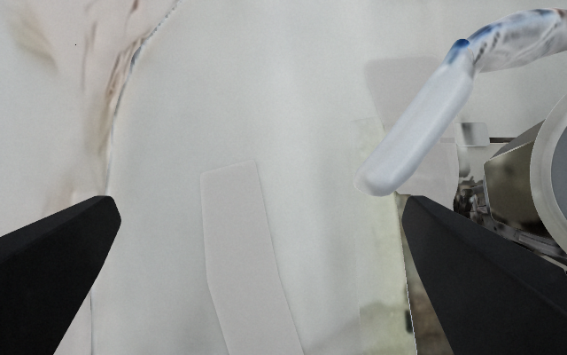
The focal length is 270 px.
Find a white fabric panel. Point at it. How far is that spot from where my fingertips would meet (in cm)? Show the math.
Where the fingertips would meet: at (261, 210), depth: about 8.1 cm
White fabric panel: at (244, 224), depth: about 28.7 cm
Forward = object depth - fingertip depth = 28.7 - 8.1 = 20.6 cm
Right of the fingertips: about -3.5 cm
Down from the fingertips: about 4.0 cm
Distance = sqrt(forward^2 + right^2 + down^2) = sqrt(20.6^2 + (-3.5)^2 + 4.0^2) = 21.3 cm
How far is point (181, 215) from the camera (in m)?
0.29
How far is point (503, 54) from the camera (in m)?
0.15
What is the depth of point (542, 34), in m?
0.15
